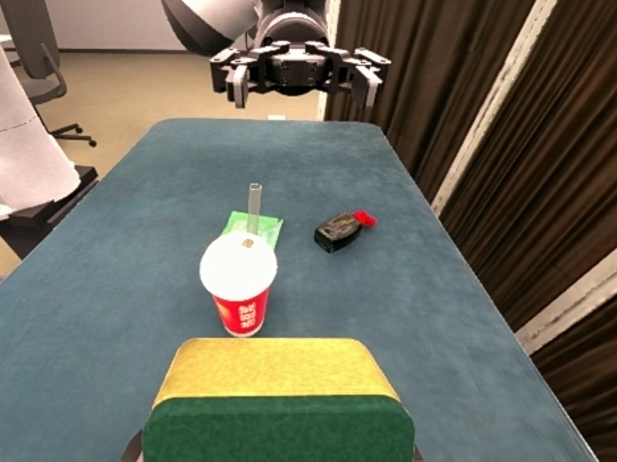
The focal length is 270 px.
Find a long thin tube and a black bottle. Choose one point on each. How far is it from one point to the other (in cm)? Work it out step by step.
Long thin tube: at (255, 197), depth ~ 26.1 cm
Black bottle: at (342, 226), depth ~ 44.9 cm
Offset in the image plane ~ 13.8 cm
Depth offset = 44.9 - 26.1 = 18.8 cm
Straight-line distance = sqrt(offset in the image plane**2 + depth offset**2) = sqrt(13.8**2 + 18.8**2) = 23.3 cm
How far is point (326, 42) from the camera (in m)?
0.273
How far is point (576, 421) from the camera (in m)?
0.604
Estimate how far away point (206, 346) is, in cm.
9.4
